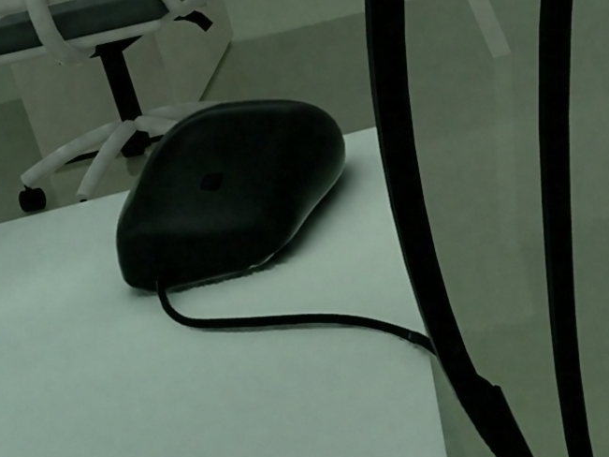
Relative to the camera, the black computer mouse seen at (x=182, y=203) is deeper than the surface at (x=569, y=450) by 0.290 m.
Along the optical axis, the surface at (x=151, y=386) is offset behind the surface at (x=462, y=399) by 0.170 m.
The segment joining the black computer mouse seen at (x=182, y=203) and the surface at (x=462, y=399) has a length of 0.246 m.
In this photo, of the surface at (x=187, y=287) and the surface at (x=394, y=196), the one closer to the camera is the surface at (x=394, y=196).
